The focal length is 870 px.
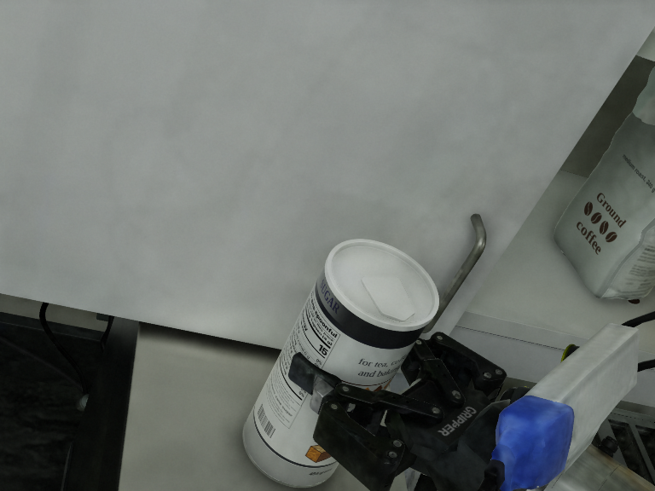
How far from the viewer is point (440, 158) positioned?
606 millimetres

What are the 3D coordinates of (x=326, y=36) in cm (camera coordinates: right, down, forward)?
(-0.1, -13.0, 53.8)

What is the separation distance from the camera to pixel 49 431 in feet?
3.658

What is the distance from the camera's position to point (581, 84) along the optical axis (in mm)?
576

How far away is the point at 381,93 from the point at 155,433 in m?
0.288

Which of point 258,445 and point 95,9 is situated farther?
point 258,445

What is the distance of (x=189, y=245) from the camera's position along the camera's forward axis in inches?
25.15

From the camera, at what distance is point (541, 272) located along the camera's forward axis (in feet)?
2.731

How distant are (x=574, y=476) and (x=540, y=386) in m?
0.068

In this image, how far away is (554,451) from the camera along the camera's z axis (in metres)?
0.425

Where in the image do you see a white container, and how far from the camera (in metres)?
[386, 296], 0.545 metres

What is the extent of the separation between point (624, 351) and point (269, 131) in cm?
26.4

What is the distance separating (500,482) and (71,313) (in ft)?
2.667

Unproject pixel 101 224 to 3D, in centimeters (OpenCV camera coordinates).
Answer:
(-16.1, -1.5, 61.9)

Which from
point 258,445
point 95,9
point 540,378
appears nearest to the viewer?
point 95,9

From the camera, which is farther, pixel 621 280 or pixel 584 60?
pixel 621 280

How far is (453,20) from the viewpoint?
0.538 m

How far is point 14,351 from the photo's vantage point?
112.2 centimetres
